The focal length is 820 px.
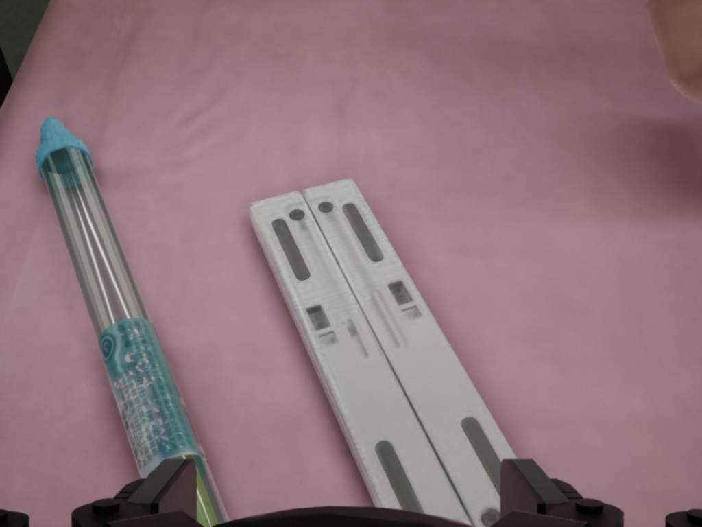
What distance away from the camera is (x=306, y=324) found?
1.277 ft

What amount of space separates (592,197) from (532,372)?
132 millimetres

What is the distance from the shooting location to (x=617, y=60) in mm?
563

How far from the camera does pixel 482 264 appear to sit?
43.6cm

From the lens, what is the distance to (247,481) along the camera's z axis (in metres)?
0.351

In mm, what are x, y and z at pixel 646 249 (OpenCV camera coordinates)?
(158, -8, 442)

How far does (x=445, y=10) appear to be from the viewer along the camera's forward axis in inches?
23.96

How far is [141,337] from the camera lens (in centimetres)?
36.8

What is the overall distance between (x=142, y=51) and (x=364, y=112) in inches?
6.67

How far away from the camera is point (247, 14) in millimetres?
608

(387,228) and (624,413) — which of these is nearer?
(624,413)

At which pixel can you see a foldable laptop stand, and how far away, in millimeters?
(426,414), 355 millimeters

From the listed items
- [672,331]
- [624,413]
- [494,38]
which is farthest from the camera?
[494,38]

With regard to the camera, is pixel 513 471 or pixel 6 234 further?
pixel 6 234

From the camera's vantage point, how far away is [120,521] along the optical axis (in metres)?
0.129

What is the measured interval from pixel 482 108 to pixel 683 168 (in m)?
0.127

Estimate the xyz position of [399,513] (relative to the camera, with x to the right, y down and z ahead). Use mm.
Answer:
(4, 21, 70)

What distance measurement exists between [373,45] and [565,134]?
0.154 m
